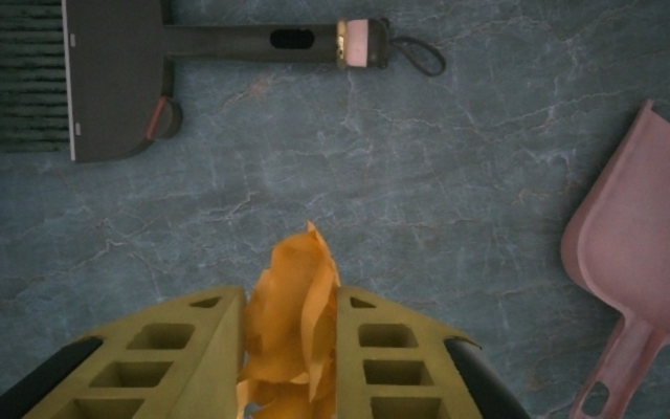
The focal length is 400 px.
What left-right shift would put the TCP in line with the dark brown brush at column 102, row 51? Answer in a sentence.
Laterally, the dark brown brush at column 102, row 51 lies away from the gripper tips by 13.5 cm to the left.
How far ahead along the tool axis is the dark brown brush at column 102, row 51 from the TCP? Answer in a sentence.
The approach-axis offset between the TCP and the dark brown brush at column 102, row 51 is 18.2 cm.
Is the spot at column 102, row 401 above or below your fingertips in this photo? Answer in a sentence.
The spot at column 102, row 401 appears below the fingertips in the photo.
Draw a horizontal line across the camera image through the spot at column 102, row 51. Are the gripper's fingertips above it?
No.
